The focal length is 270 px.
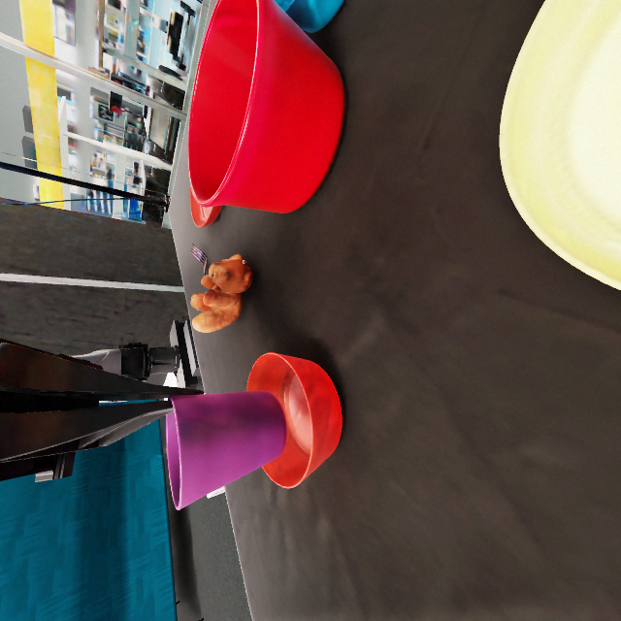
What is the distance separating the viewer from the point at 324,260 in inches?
10.56

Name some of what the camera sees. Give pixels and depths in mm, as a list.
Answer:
- big red pot (267, 142): 209 mm
- purple cup (215, 436): 184 mm
- teddy bear (225, 277): 365 mm

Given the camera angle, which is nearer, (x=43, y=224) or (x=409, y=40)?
(x=409, y=40)

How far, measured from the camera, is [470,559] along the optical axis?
0.16 metres

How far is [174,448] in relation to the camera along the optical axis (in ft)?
0.74

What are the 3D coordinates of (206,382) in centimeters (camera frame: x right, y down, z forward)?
(-20.9, 14.5, 54.7)

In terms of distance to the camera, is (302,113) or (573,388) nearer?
(573,388)

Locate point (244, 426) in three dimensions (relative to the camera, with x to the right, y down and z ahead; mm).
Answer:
(-48, 84, 197)

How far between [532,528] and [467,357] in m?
0.09

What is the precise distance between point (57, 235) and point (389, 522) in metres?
1.91

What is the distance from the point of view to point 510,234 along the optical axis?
147mm

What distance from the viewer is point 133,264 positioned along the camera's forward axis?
1.53 m

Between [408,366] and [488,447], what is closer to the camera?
[488,447]

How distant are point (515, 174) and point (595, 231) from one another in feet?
0.14

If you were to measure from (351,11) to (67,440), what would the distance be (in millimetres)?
392

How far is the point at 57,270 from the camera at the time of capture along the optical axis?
4.220 feet

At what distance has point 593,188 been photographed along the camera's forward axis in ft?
0.40

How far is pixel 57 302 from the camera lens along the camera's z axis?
134.3 cm
